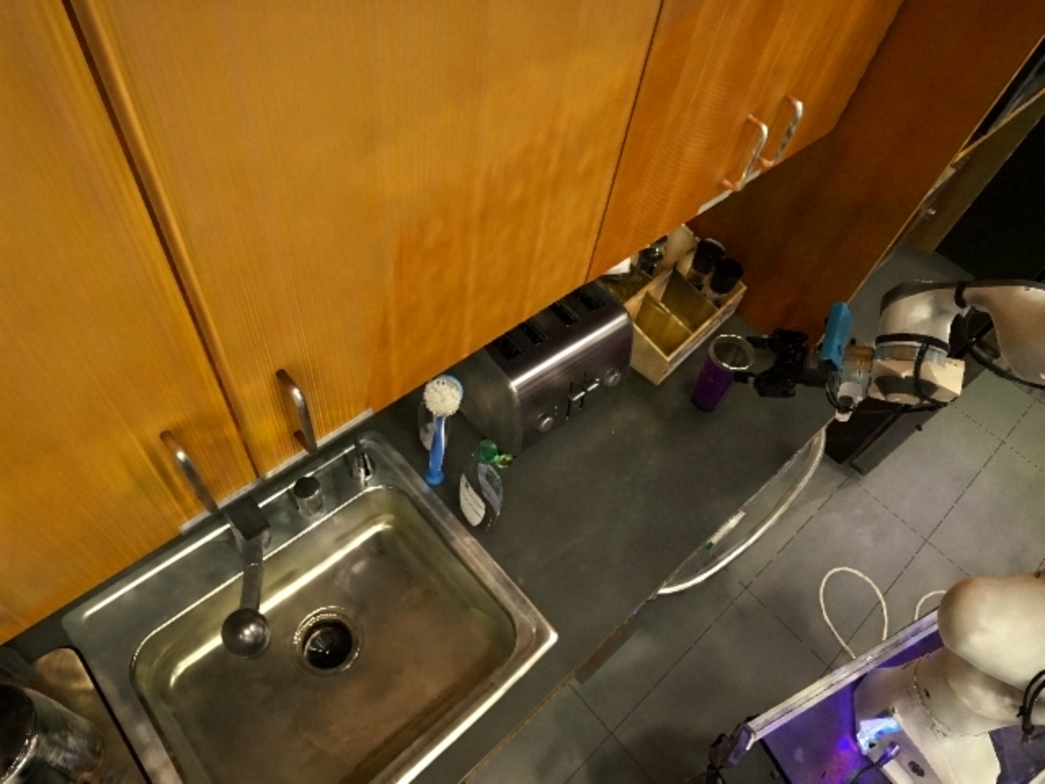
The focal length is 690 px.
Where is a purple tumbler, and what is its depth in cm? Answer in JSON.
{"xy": [738, 355], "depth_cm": 131.2}
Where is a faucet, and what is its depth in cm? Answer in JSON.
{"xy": [252, 641], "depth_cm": 84.8}
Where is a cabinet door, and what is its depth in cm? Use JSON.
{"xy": [667, 178], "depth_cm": 84.2}
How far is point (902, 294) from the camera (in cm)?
104.8
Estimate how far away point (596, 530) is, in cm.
120.4
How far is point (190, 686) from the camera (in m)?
1.103
